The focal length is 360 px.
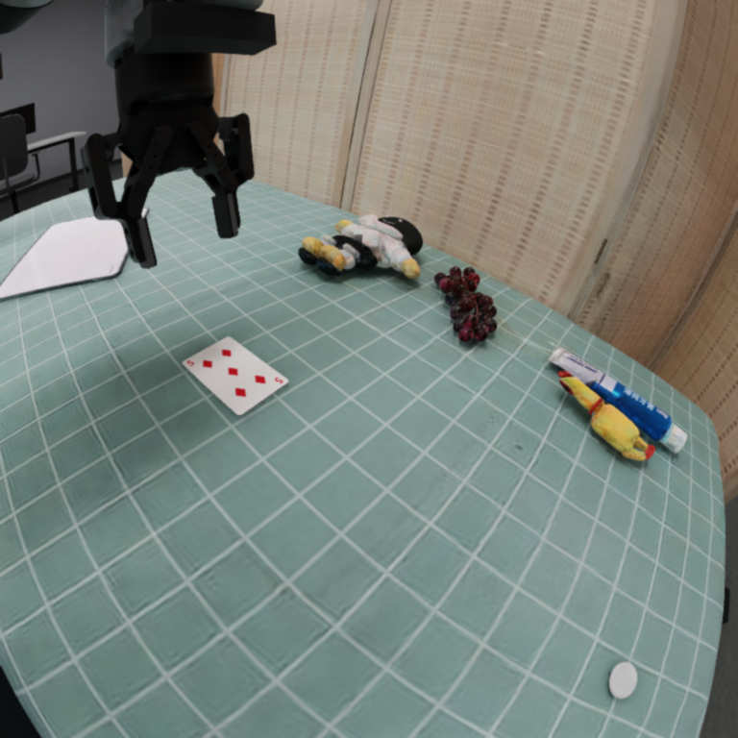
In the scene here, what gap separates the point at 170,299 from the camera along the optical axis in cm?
36.8

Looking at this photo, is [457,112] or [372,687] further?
[457,112]

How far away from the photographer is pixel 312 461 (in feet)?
0.827

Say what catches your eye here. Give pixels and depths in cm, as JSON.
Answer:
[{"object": "yellow rubber chicken", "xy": [611, 421], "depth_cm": 29.9}, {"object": "round disc", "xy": [627, 676], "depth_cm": 13.7}, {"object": "white board", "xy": [81, 243], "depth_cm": 44.0}, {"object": "playing card", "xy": [238, 371], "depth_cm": 30.2}]

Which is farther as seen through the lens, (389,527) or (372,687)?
(389,527)

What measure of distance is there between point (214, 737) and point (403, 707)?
0.103 m

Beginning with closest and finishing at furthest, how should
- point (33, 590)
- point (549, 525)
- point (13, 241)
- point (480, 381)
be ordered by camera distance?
1. point (33, 590)
2. point (549, 525)
3. point (480, 381)
4. point (13, 241)

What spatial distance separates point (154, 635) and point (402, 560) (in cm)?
15.9

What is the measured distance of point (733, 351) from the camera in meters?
0.455

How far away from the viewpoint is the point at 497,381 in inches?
14.06

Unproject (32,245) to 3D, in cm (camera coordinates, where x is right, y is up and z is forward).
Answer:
(-60.1, 22.0, 42.2)

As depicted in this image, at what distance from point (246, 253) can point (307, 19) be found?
581 mm

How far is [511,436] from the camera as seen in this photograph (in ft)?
0.991

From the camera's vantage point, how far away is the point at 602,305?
1.758ft

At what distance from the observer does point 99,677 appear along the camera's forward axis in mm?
107

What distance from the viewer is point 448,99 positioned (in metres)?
0.470

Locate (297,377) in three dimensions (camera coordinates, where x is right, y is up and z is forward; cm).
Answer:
(-6.3, -0.7, 31.3)

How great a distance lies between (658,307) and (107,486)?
933 mm
